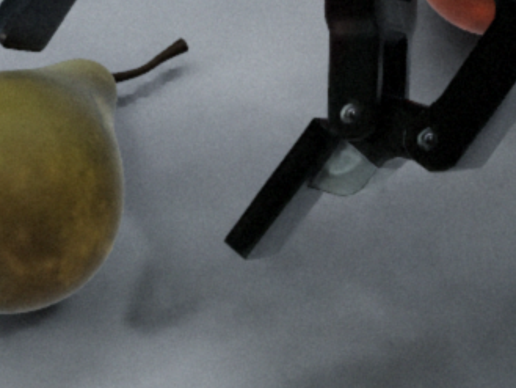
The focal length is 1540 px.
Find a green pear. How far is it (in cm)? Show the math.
Pixel: (27, 230)
Endpoints: (20, 69), (61, 300)
Span in pixels = sqrt((61 - 20)^2 + (300 - 69)^2) = 235 px
Real span ≈ 6.3 cm
Depth = focal length * real span / span in pixels = 1540 * 6.3 / 235 = 41.3 cm
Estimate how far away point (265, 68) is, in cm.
49.1
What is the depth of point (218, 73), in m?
0.49
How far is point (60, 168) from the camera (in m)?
0.38
